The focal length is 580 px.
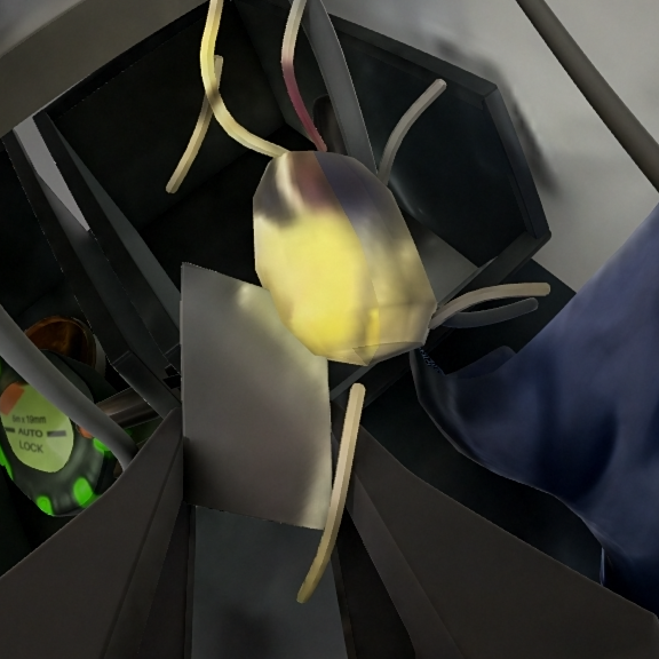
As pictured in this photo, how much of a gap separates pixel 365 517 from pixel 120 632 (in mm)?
37

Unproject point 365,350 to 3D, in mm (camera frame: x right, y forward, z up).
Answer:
(6, 95, -3)

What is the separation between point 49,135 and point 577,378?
0.272 metres

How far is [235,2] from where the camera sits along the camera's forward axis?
1.017ft

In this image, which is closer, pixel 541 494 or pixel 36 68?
pixel 36 68

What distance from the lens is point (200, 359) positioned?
0.096m

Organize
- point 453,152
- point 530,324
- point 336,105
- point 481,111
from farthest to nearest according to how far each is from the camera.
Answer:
point 530,324, point 453,152, point 481,111, point 336,105

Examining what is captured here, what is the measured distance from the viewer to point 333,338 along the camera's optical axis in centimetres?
9.3

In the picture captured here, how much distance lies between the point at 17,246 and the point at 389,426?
0.854ft

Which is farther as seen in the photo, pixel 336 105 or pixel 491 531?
pixel 336 105

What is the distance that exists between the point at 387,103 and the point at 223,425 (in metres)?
0.212

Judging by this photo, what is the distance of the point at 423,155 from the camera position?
268 millimetres

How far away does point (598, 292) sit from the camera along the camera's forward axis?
15.6cm

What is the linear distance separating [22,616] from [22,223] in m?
0.344

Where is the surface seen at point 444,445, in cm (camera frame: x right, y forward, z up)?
(5.5, 26.8, -5.6)

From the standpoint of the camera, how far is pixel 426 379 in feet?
0.509

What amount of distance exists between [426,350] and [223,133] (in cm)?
23.1

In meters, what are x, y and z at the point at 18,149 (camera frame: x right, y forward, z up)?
(-0.168, 0.269, 0.094)

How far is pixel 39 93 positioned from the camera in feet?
0.274

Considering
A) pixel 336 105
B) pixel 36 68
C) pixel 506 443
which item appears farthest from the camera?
pixel 506 443

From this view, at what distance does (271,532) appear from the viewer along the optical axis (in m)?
0.267

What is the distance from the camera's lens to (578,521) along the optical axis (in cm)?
23.4

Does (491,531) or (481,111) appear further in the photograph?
(481,111)
